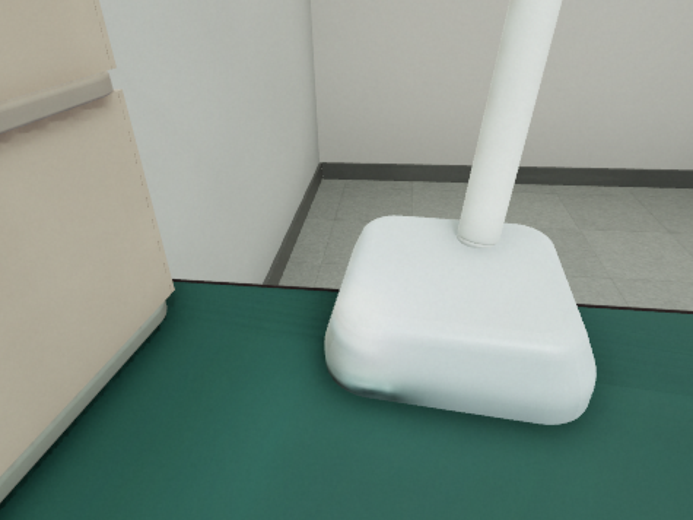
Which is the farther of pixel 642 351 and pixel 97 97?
pixel 642 351

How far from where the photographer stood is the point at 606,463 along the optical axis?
0.371ft

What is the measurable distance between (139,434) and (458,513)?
0.266 feet

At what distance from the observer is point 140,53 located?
2.057 feet

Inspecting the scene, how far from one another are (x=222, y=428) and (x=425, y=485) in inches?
2.08

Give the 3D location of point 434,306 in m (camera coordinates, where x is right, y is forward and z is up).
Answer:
(0.024, 0.127, -0.012)

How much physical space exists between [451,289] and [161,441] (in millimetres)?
88

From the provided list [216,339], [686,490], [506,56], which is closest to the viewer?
[686,490]

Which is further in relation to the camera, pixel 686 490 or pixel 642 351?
pixel 642 351

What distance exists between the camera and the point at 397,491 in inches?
4.26

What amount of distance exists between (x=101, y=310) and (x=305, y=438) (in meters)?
0.066

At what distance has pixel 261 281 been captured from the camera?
4.226 ft

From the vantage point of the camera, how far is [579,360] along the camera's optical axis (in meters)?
0.117

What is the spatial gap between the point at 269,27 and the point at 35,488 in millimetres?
1306

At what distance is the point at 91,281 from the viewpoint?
0.397 ft

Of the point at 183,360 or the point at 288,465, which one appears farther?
the point at 183,360

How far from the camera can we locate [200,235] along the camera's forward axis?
2.856 ft

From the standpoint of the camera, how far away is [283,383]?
134mm

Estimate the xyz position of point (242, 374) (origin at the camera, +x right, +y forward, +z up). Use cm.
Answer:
(-3.1, 13.7, -3.3)

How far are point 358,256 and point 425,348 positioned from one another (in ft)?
0.138

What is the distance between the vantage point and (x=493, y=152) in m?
0.139

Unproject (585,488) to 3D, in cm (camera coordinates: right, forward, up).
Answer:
(5.4, 10.8, -5.1)

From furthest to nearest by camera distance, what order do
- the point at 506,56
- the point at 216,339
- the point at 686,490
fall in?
the point at 216,339 → the point at 506,56 → the point at 686,490
